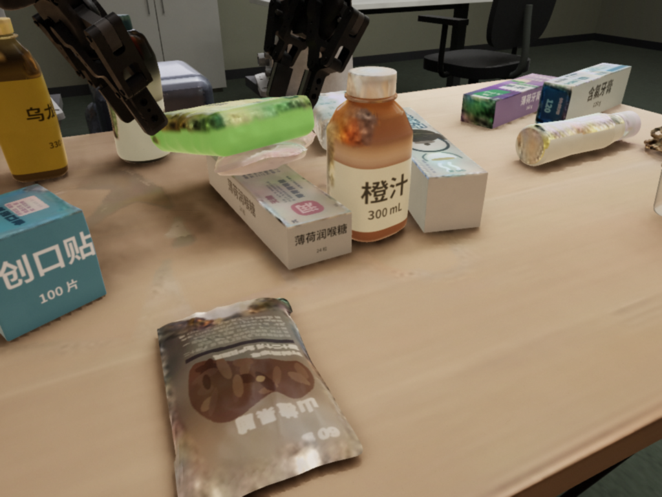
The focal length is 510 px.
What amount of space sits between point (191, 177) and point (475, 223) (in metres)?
0.326

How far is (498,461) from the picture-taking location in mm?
262

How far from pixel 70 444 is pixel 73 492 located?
3.1 cm

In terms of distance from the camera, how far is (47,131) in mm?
564

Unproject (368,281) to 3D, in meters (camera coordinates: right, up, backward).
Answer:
(0.030, -0.026, -0.405)

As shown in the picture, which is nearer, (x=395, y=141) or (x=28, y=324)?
(x=28, y=324)

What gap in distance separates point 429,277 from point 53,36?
350mm

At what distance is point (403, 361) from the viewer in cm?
32.6

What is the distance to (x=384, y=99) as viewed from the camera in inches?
16.09

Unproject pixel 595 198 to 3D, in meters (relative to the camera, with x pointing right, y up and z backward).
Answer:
(0.278, 0.053, -0.536)

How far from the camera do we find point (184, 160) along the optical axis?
25.33 inches

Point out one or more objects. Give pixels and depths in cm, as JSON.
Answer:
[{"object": "green tissue pack", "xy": [288, 116], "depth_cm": 46.9}, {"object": "white cylinder", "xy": [555, 146], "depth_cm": 59.3}, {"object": "amber bottle", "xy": [384, 181], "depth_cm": 42.6}, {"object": "flat foil packet", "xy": [240, 420], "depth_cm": 26.5}]

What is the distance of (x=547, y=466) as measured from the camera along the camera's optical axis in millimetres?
259

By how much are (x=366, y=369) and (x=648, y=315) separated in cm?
21.2

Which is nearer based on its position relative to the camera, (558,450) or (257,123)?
(558,450)

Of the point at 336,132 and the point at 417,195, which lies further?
the point at 417,195

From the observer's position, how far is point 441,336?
13.65 inches

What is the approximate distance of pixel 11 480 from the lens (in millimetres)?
255
